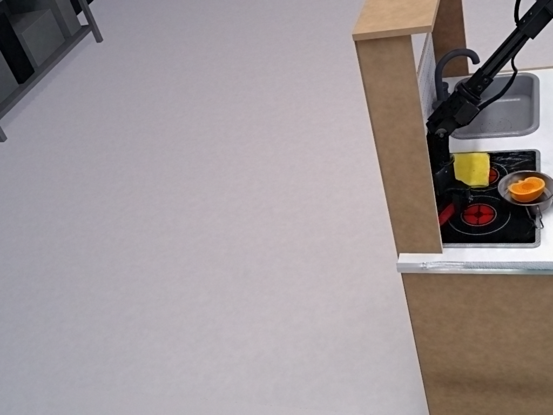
true distance the halved orange fruit @ (x=521, y=188) to pixel (x=406, y=195) (metres): 0.23
measured distance pixel (x=440, y=51) to pixel (x=486, y=355) (metres): 0.70
d(pixel (x=458, y=232), pixel (x=524, y=113)) (metres): 0.47
3D dist pixel (x=472, y=260) to pixel (x=469, y=326) (metres): 0.17
additional distance pixel (x=440, y=51) beyond pixel (x=486, y=355) (metres): 0.30
pixel (x=406, y=195) vs pixel (x=524, y=113) nearer: pixel (x=406, y=195)
the halved orange fruit @ (x=521, y=188) observed depth (metres): 1.20
distance camera to pixel (x=472, y=260) (metres): 1.15
